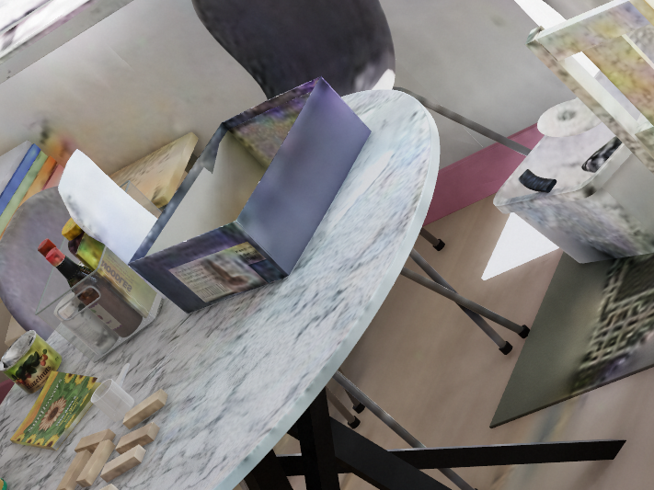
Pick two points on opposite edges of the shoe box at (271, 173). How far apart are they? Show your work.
Physical span ≈ 40.3 cm
Endpoints: (181, 309), (330, 86)
Span in the image = √((330 − 181)² + (309 − 86)²) = 268 px
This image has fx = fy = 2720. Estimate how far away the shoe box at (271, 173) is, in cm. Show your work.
Depth = focal length × physical span / span in the image = 2720 × 40.3 / 268 = 409.0 cm
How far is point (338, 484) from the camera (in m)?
4.09
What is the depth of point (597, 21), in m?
4.36
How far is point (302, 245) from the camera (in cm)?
392.8
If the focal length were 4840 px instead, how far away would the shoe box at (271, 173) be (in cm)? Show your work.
Depth = focal length × physical span / span in the image = 4840 × 40.3 / 268 = 727.8 cm
